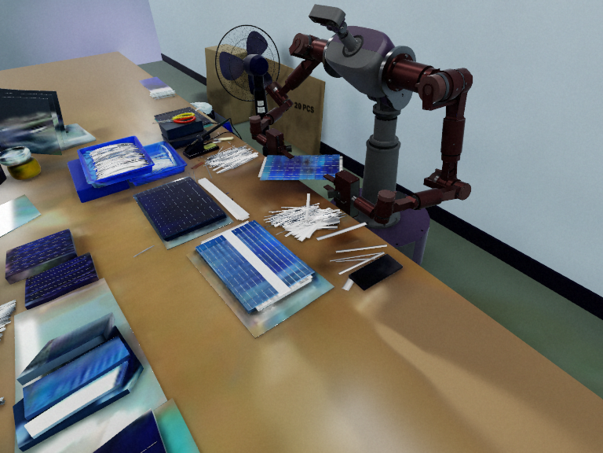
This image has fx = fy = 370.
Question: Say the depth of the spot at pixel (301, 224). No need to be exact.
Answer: Approximately 1.2 metres

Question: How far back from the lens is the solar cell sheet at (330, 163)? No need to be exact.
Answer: Approximately 1.5 metres

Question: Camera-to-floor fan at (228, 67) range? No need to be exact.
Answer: Approximately 2.1 metres

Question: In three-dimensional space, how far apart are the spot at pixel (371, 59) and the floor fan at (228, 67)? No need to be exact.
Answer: Approximately 1.1 metres

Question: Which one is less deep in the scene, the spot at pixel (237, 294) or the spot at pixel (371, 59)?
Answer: The spot at pixel (237, 294)

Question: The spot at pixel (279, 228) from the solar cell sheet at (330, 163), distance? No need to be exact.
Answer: Approximately 0.5 metres

